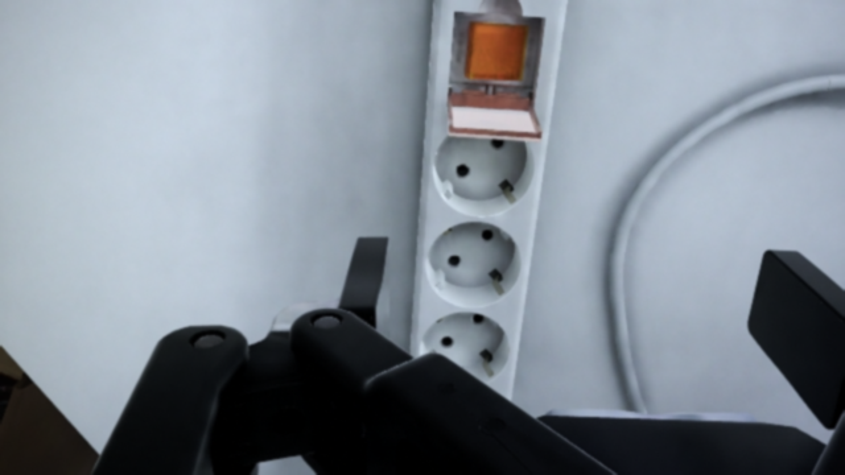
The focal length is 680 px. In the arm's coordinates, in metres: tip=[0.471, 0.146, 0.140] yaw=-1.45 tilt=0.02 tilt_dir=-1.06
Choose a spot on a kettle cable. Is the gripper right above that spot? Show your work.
Kettle cable: pixel (623, 232)
Going straight down, the gripper lands at: (507, 135)
Gap right in the image ≈ 0.059 m
Gap up in the image ≈ -0.050 m
Image right, in the arm's axes = (cos(yaw), sin(yaw)) = (cos(-1.45), sin(-1.45)) = (0.121, -0.993)
Image up, in the arm's axes = (-sin(yaw), cos(yaw)) = (0.993, 0.121)
Move = gap right × image right + gap up × image up = 0.059 × (0.121, -0.993) + (-0.050) × (0.993, 0.121) = (-0.043, -0.065) m
Target = tip + move = (0.471, 0.146) + (-0.043, -0.065) = (0.428, 0.081) m
Distance to move = √((-0.043)² + (-0.065)²) = 0.078 m
Lined up (within 0.02 m)? 0.078 ≥ 0.02, so no
